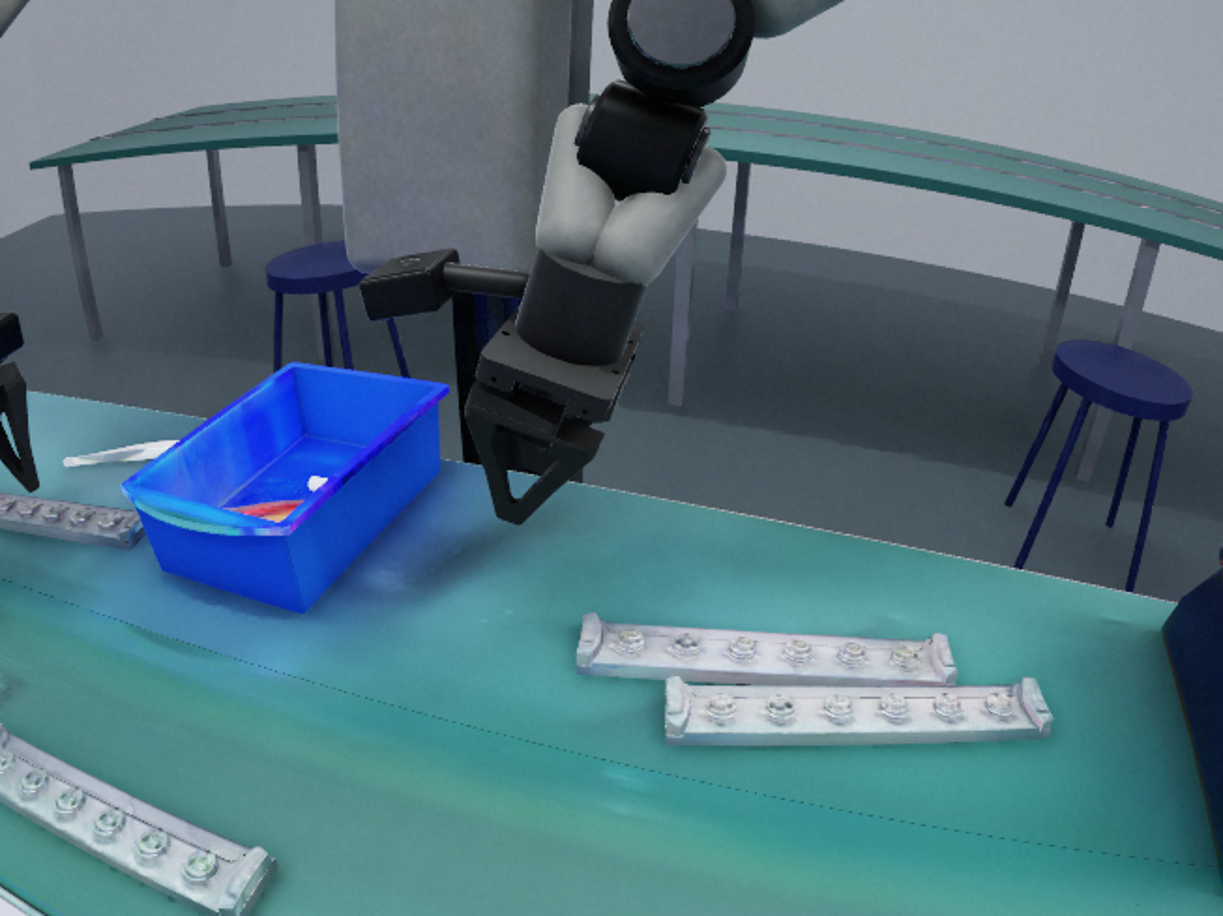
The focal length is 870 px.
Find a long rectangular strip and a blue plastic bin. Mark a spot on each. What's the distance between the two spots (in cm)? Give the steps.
Long rectangular strip: at (815, 656), depth ≈ 49.6 cm
Blue plastic bin: at (191, 536), depth ≈ 48.6 cm
Gap across the image ≈ 39.7 cm
Depth gap = 49.6 − 48.6 = 1.0 cm
Straight-line distance = √(gap across the image² + depth gap²) = √(39.7² + 1.0²) = 39.7 cm
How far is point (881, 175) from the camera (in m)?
1.86
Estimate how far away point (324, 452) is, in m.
0.64
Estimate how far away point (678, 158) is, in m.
0.36
